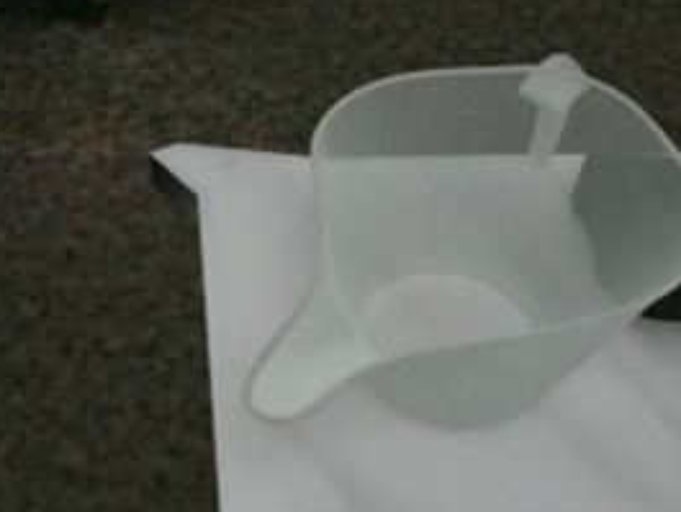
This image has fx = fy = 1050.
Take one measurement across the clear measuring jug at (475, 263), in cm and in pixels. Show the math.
Real size ≈ 16.8 cm
Edges: (473, 426), (479, 67)
Size in the image = sqrt((479 - 473)^2 + (426 - 67)^2) = 359 px
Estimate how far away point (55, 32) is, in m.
1.952
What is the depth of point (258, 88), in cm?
189.4
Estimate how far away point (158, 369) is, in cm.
150.6
